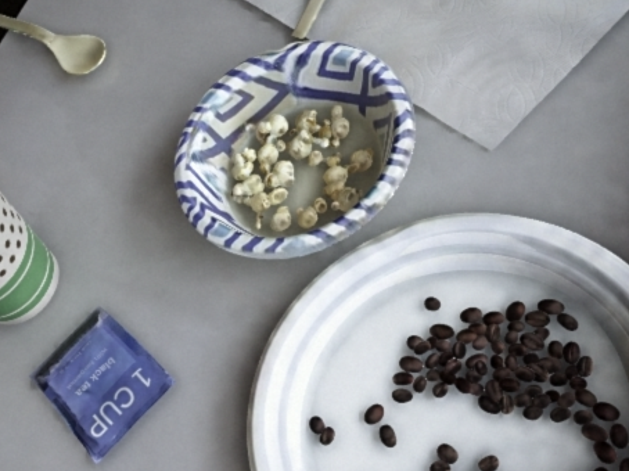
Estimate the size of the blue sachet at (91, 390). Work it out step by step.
True size ≈ 6.5 cm
Endpoints: (63, 419), (138, 343)
Apparent size = √((138 - 63)² + (419 - 343)²) = 107 px
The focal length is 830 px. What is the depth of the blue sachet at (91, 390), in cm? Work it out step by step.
Depth = focal length · true size / apparent size = 830 · 6.5 / 107 = 50.4 cm
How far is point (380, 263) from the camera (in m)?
0.465
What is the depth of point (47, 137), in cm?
61.5
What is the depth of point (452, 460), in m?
0.419
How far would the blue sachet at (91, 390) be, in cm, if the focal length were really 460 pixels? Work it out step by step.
Depth = focal length · true size / apparent size = 460 · 6.5 / 107 = 27.9 cm
